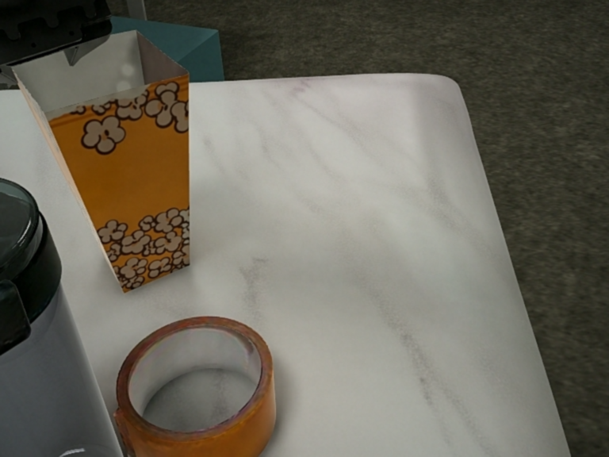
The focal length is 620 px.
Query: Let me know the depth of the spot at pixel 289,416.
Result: The spot at pixel 289,416 sits 0.39 meters from the camera.
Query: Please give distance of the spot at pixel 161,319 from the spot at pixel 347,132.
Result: The spot at pixel 347,132 lies at a distance from the spot at pixel 161,319 of about 0.30 meters.
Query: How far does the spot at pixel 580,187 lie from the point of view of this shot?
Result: The spot at pixel 580,187 is at a depth of 1.79 meters.
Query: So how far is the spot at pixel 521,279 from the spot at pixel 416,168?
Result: A string stretched from the spot at pixel 521,279 to the spot at pixel 416,168 would measure 1.01 meters.
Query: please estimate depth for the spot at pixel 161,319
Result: Looking through the camera, the spot at pixel 161,319 is about 0.46 meters away.
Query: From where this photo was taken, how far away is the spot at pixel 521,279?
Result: The distance between the lens and the spot at pixel 521,279 is 1.51 meters.
